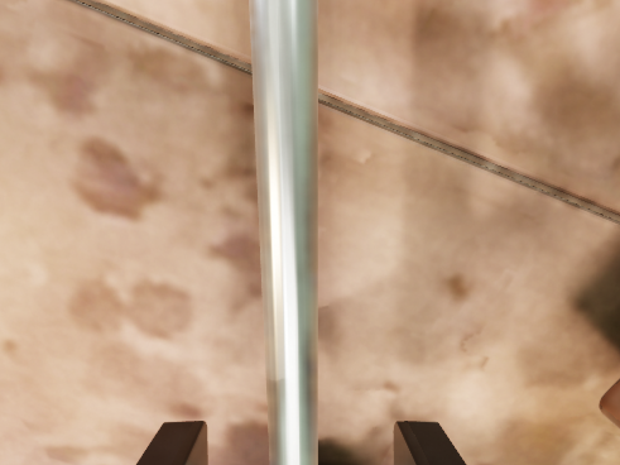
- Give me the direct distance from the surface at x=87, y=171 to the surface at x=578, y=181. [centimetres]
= 9.3
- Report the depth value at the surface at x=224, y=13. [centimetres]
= 6.2
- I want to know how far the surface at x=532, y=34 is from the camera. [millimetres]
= 64
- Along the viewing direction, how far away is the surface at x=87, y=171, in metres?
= 0.070
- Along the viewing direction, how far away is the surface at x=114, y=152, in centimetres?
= 6.9
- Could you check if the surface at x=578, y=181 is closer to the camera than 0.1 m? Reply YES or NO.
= YES.
